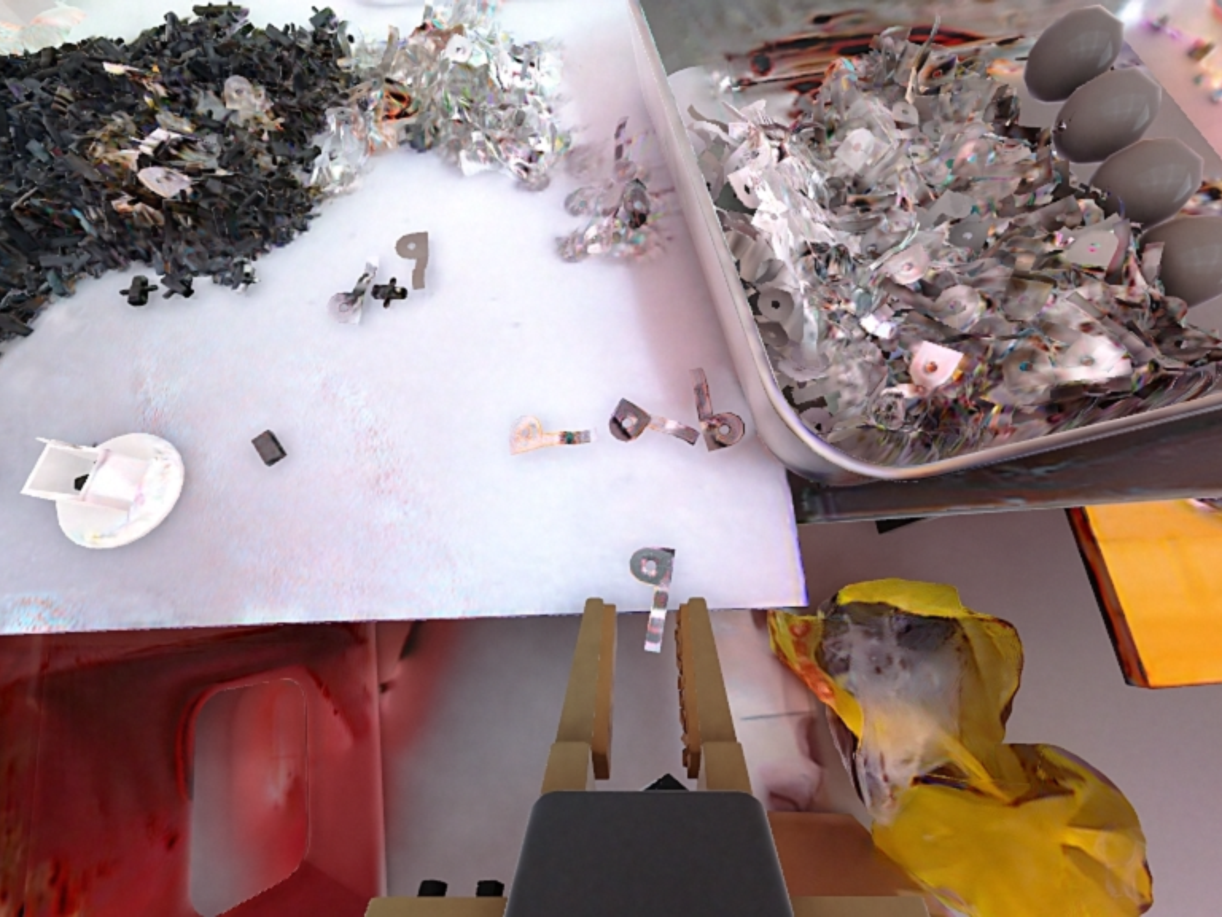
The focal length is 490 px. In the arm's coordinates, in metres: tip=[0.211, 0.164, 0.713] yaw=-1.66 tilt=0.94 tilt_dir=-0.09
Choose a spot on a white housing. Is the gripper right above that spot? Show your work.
White housing: at (131, 510)
Where the gripper would land: (644, 617)
Offset right in the image ≈ -0.139 m
Offset up in the image ≈ 0.028 m
Image right, in the arm's axes = (cos(yaw), sin(yaw)) = (cos(-1.66), sin(-1.66)) = (-0.089, -0.996)
Image up, in the arm's axes = (-sin(yaw), cos(yaw)) = (0.996, -0.089)
Move = offset right × image right + offset up × image up = -0.139 × (-0.089, -0.996) + 0.028 × (0.996, -0.089) = (0.040, 0.136) m
New position = tip + move = (0.211, 0.164) + (0.040, 0.136) = (0.251, 0.300) m
Length of the move = √(0.040² + 0.136²) = 0.142 m
Lined up (within 0.02 m)? 0.142 ≥ 0.02, so no
